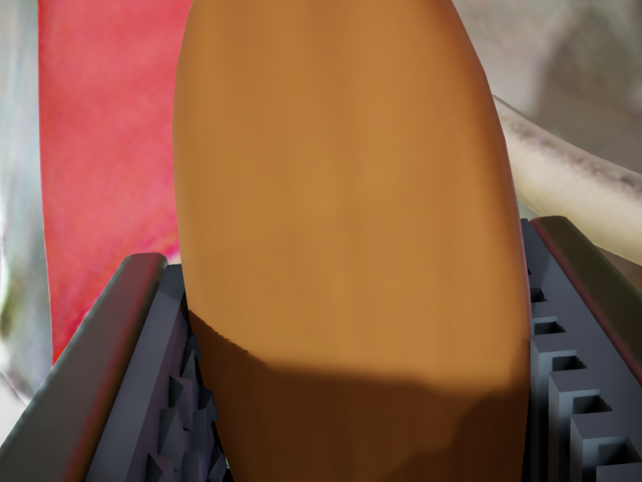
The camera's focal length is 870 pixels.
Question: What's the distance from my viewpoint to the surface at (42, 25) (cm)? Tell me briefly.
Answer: I'd say 21.4 cm.

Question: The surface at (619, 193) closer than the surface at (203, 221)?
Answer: no

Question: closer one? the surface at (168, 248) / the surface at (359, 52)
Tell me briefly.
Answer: The nearer one is the surface at (359, 52).

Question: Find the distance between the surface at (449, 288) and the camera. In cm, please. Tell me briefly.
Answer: The camera is 4.6 cm from the surface at (449, 288).

